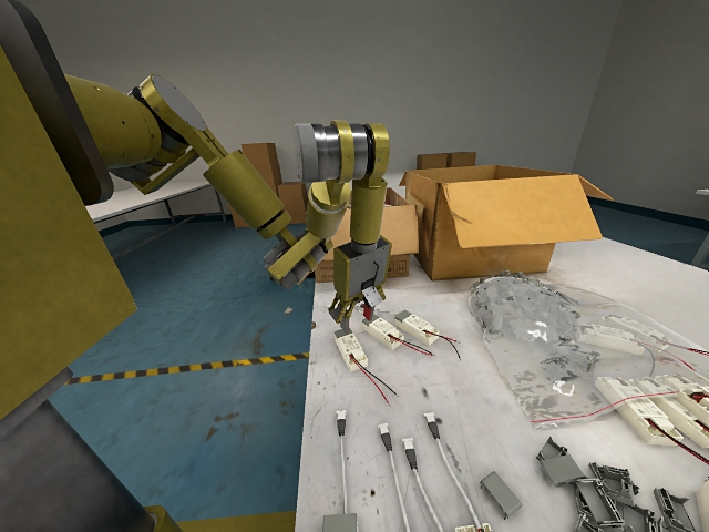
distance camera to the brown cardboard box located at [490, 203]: 674 mm
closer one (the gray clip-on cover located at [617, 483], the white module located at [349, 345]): the gray clip-on cover
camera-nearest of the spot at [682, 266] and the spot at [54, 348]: the spot at [54, 348]
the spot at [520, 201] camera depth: 676 mm
